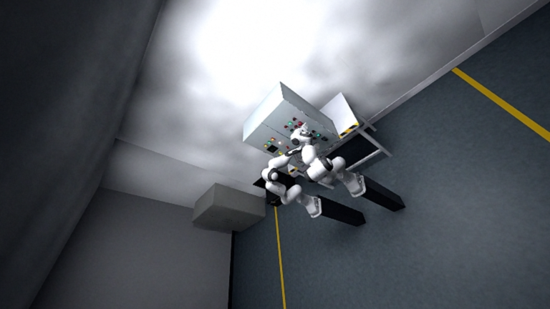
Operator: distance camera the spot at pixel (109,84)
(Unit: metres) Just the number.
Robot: 1.35
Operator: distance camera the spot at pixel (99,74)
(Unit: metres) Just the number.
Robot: 1.08
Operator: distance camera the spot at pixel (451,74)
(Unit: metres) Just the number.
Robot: 2.40
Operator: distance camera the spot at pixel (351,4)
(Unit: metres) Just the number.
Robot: 1.84
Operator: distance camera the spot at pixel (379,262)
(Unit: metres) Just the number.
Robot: 2.24
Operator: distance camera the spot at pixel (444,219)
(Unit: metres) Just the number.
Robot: 1.95
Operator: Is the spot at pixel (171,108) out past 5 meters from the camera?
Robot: no
